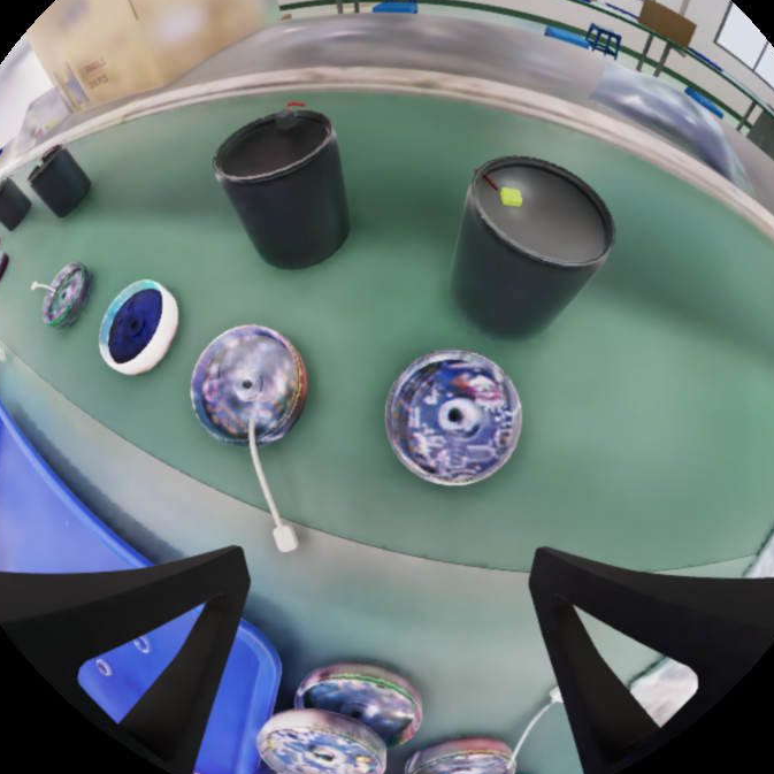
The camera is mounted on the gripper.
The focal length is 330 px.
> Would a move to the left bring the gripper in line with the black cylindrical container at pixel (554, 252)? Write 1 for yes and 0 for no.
0
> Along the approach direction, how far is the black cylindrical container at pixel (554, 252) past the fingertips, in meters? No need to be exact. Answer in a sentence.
The axial distance from the jaws to the black cylindrical container at pixel (554, 252) is 0.04 meters.
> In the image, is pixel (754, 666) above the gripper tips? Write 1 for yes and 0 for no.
0.
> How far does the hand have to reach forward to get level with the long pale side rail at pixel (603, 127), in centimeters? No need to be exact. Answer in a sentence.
The forward offset of the long pale side rail at pixel (603, 127) from the gripper's fingertips along the approach axis is 20 centimeters.
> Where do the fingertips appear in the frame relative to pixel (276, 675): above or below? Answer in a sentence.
In the frame, the fingertips are above pixel (276, 675).
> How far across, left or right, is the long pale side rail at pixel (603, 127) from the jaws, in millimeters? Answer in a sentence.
The horizontal offset in the image from the tool tip to the long pale side rail at pixel (603, 127) is 238 millimeters right.
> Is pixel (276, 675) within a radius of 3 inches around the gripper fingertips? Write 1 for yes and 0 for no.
0
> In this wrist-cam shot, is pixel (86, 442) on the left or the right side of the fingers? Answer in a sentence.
Relative to my fingers, pixel (86, 442) is on my left.
